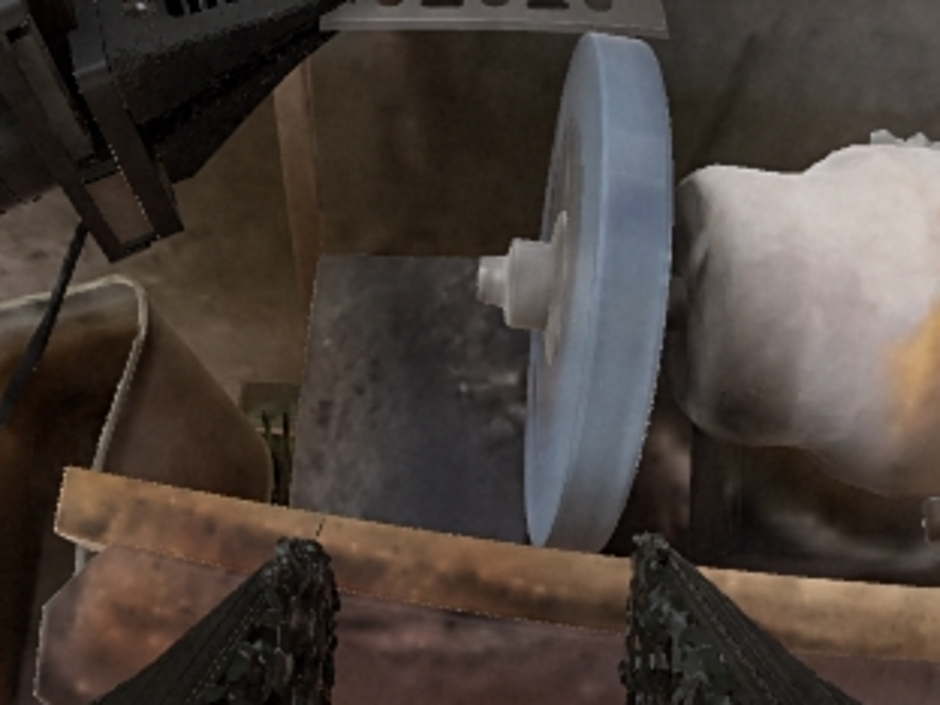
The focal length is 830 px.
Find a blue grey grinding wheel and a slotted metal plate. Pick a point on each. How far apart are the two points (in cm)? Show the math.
Blue grey grinding wheel: pixel (576, 435), depth: about 16.3 cm
Slotted metal plate: pixel (640, 1), depth: about 20.7 cm
Offset across the image: about 11.9 cm
Depth offset = 20.7 - 16.3 = 4.4 cm
Distance = sqrt(offset across the image^2 + depth offset^2) = sqrt(11.9^2 + 4.4^2) = 12.7 cm
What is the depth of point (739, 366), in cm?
17.6
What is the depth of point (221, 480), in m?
0.408
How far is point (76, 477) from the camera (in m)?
0.156
